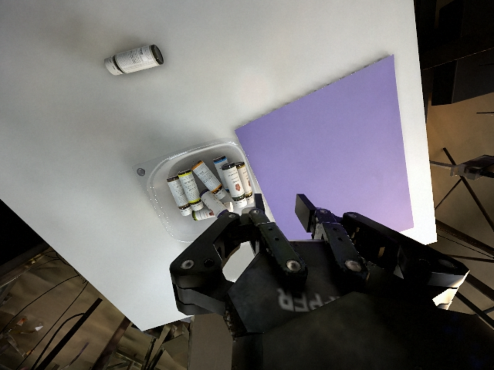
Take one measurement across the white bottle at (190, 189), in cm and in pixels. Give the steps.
Real span: about 6.5 cm
Edges: (183, 170), (196, 203)
Span in the image = sqrt((196 - 183)^2 + (203 - 170)^2) = 35 px
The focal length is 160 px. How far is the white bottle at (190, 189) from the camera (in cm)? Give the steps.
Depth = focal length * real span / span in the image = 160 * 6.5 / 35 = 29.7 cm
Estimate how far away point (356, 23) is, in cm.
23.1
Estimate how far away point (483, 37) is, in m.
0.588
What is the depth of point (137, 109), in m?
0.276
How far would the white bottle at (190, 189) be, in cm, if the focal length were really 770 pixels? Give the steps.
Depth = focal length * real span / span in the image = 770 * 6.5 / 35 = 143.0 cm
